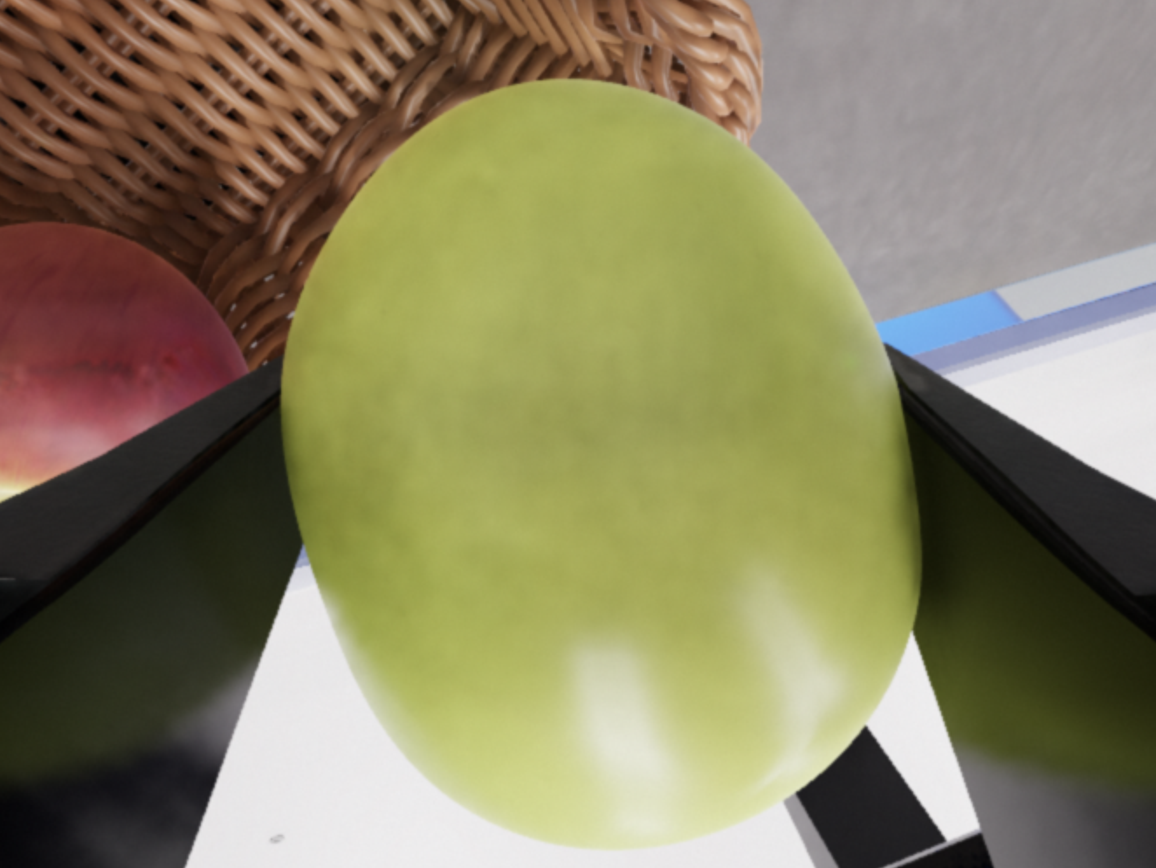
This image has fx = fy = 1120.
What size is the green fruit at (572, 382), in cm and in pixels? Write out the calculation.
Physical span ≈ 7.1 cm
Edge pixels: (477, 96), (722, 831)
Apparent span = √((722 - 477)² + (831 - 96)²) = 775 px
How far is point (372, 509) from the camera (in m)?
0.091
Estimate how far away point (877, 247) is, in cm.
33.5
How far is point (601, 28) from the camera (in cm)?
19.7
